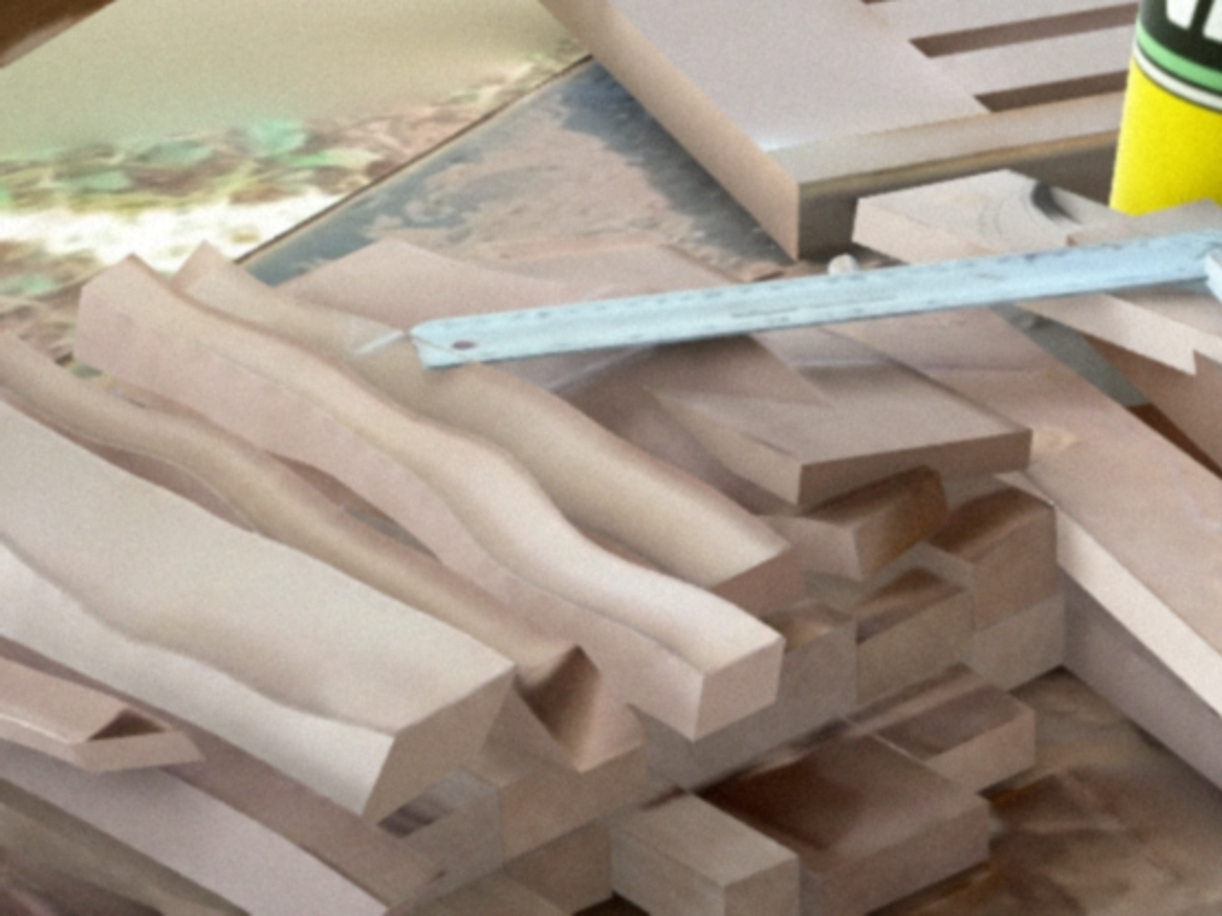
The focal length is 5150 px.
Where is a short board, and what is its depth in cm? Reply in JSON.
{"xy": [873, 415], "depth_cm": 160.9}
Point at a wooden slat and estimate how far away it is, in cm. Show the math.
Position in the image: (60, 710)
Edge pixels: (79, 766), (107, 695)
Apparent span = √((107 - 79)² + (766 - 695)²) = 76 px
Real span ≈ 2.2 cm
Depth = focal length × real span / apparent span = 5150 × 2.2 / 76 = 149.1 cm
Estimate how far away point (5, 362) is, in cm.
161.7
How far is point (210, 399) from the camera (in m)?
1.63
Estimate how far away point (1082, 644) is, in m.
1.59
